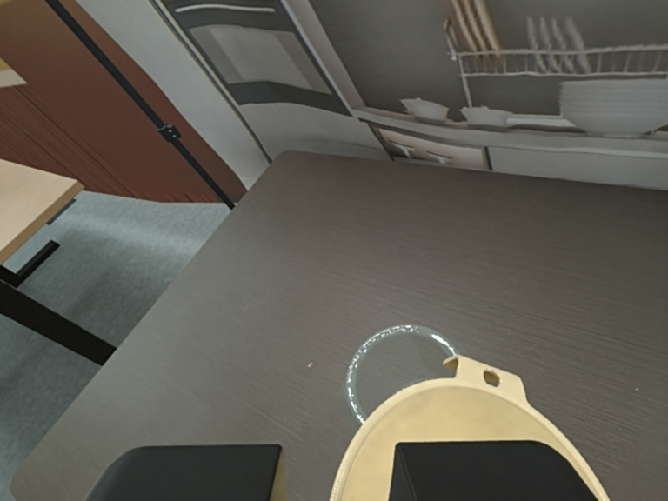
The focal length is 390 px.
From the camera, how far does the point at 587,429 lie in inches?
14.28

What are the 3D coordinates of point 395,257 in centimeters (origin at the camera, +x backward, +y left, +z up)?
(-55.8, -8.7, -1.0)

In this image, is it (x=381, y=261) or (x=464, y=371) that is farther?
(x=381, y=261)

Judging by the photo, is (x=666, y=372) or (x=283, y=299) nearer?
(x=666, y=372)

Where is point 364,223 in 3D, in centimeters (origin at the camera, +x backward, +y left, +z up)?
(-62.0, -4.7, 4.3)

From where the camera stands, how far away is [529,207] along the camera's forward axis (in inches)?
21.03

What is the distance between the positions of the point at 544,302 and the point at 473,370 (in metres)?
0.33

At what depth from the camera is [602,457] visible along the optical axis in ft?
1.14

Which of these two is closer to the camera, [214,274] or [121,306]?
[214,274]

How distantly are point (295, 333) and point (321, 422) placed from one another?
0.412 ft

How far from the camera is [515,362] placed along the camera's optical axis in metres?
0.42

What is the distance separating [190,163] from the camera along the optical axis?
1093 millimetres

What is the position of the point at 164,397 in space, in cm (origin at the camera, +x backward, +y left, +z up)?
(-54.3, 23.3, -20.2)

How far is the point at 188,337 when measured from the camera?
0.60 metres

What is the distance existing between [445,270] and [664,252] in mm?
235

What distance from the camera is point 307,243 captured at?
2.083ft

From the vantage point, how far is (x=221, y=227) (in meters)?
0.74

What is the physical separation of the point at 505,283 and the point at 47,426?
1844 millimetres

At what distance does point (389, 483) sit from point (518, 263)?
37.3 centimetres

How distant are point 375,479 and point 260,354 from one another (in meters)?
0.37

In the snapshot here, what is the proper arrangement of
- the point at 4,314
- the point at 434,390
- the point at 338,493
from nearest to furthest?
1. the point at 338,493
2. the point at 434,390
3. the point at 4,314

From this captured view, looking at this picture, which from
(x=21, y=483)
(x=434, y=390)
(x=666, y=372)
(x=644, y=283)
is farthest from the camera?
(x=21, y=483)

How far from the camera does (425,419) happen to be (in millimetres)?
183
